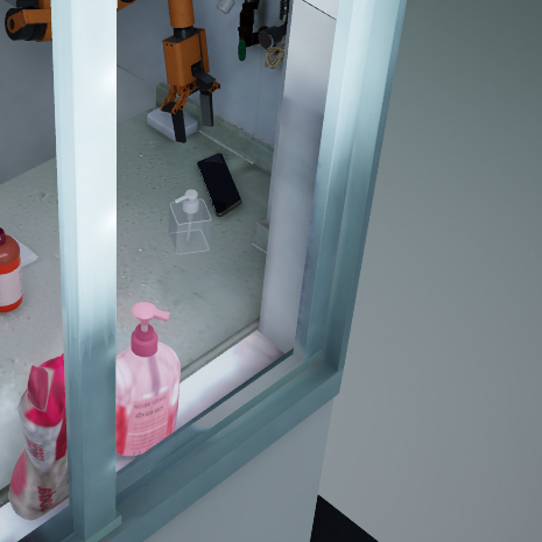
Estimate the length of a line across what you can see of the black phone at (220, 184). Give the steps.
Actual size: about 5.6 cm
Edges: (206, 190), (233, 179)
Apparent size = sqrt((233 - 206)^2 + (190 - 179)^2) = 29 px
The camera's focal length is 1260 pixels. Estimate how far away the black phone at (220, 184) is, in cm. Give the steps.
Depth = focal length * actual size / apparent size = 1260 * 5.6 / 29 = 243.3 cm
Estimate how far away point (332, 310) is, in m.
1.830
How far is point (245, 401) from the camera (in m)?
1.805
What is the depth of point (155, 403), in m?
1.761
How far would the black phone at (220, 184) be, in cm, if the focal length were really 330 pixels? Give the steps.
Depth = focal length * actual size / apparent size = 330 * 5.6 / 29 = 63.7 cm
